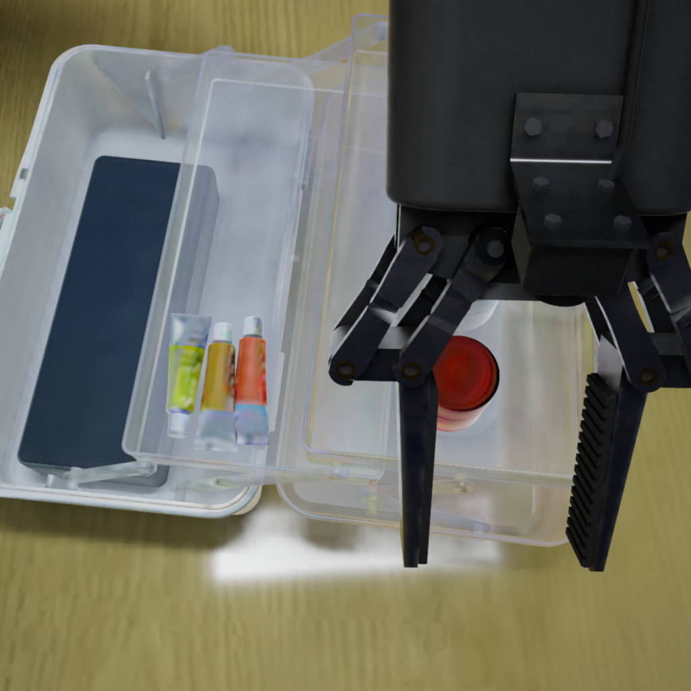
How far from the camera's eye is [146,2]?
0.56 meters

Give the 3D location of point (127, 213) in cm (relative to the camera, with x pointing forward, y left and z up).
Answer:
(45.3, 13.0, 7.9)

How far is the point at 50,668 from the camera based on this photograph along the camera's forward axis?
1.283 ft

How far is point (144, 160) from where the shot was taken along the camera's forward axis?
468 millimetres

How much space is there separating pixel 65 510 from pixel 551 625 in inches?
10.73

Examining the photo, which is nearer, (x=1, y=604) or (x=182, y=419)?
(x=182, y=419)

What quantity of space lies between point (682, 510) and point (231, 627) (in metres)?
0.26

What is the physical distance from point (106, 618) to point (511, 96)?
0.34 m

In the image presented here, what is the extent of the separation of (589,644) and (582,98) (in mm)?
314

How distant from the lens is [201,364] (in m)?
0.37

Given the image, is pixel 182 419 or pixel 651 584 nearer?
pixel 182 419

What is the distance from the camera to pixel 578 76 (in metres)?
0.19

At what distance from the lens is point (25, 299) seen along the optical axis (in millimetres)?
429

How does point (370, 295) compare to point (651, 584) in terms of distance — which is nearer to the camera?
point (370, 295)

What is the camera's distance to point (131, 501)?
355mm

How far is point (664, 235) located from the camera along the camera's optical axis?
0.21 meters

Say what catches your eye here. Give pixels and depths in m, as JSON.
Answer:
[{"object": "red paint tube", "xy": [246, 377], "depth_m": 0.366}, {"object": "ochre paint tube", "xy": [223, 431], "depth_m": 0.359}, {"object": "yellow-green paint tube", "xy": [187, 378], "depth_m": 0.363}]

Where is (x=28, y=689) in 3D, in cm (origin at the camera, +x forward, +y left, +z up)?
(38.7, 16.2, -17.6)
